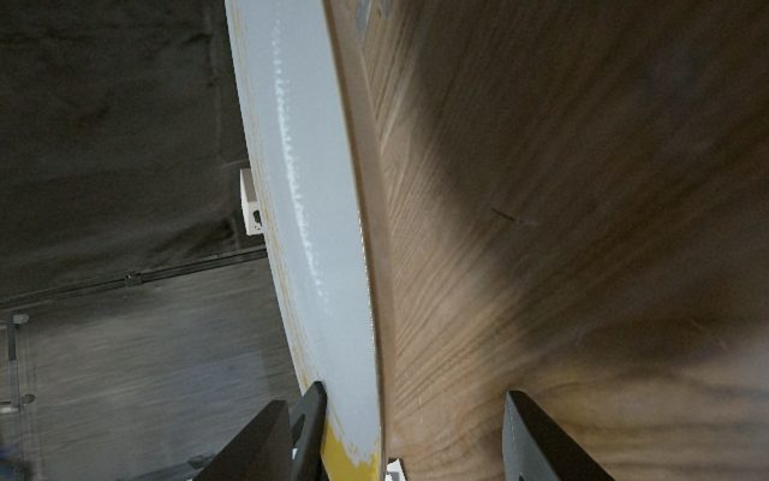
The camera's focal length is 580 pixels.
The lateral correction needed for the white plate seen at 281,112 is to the left.
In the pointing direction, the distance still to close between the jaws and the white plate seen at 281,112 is 7.3 in.
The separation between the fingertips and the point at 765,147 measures 4.3 in.
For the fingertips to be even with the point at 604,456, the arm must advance 3.2 in.
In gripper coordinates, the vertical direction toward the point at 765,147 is up.
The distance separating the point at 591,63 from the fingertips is 5.5 in.
